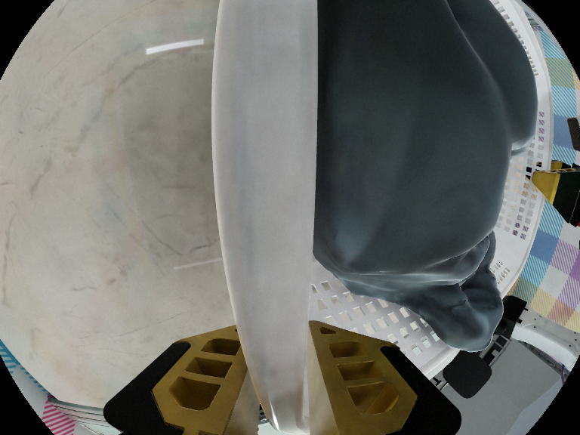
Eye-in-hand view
<question>How much distance separates the camera from the surface at (155,138), in metres?</question>
<answer>about 0.103 m</answer>
<question>Could you tell me how far apart the surface at (62,124) and the surface at (292,217) really are, in metres?</question>
<answer>about 0.158 m</answer>
<question>Which of the surface at (271,319) and the surface at (347,291) is the camera farther from?</question>
<answer>the surface at (347,291)</answer>
<question>The surface at (292,217) and the surface at (193,187): which of them is farther from the lens?</question>
<answer>the surface at (193,187)</answer>
<question>Estimate how far from the lens the surface at (62,124) is. Report lengths in metres.</question>
<answer>about 0.074 m</answer>
<question>How far does the camera sit from the surface at (167,199), in metres?</question>
<answer>about 0.116 m</answer>
<question>I want to know how far the surface at (167,199) is from the surface at (193,187). Report lengths in metres.</question>
<answer>about 0.018 m</answer>
<question>What distance is there between the surface at (271,319) and the surface at (347,291), in metres?</question>
<answer>about 0.129 m</answer>
